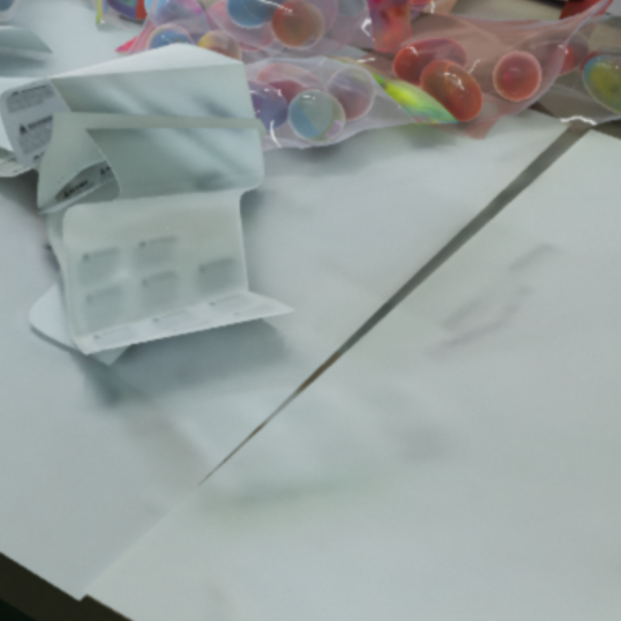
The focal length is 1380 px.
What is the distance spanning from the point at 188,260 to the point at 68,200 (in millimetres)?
79

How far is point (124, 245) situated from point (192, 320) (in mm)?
48

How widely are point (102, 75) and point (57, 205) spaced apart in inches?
2.65

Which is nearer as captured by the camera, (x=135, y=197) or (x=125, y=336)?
(x=125, y=336)

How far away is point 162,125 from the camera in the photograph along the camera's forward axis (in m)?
0.67

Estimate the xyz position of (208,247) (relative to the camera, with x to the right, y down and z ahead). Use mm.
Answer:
(-47, -29, 640)

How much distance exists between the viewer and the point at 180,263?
0.63 m

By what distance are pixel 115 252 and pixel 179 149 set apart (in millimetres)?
82

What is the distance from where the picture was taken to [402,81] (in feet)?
2.65

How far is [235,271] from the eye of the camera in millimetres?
640

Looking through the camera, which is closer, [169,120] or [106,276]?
[106,276]

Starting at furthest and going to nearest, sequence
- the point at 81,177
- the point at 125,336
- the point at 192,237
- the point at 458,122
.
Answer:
the point at 458,122, the point at 81,177, the point at 192,237, the point at 125,336

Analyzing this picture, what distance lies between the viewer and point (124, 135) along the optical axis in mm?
657

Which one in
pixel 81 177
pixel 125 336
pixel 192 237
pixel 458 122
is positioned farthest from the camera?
pixel 458 122

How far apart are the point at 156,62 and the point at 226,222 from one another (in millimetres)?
90

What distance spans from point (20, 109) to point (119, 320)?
144 millimetres

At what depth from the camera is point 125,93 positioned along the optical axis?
0.66 m

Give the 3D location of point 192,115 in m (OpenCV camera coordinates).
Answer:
(-0.059, -0.096, 0.683)

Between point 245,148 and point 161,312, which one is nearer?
point 161,312

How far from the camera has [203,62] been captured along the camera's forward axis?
2.254 ft

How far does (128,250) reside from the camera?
625mm

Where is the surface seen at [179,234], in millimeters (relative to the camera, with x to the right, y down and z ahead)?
(-61, -35, 639)

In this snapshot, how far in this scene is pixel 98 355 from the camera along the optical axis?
0.60m
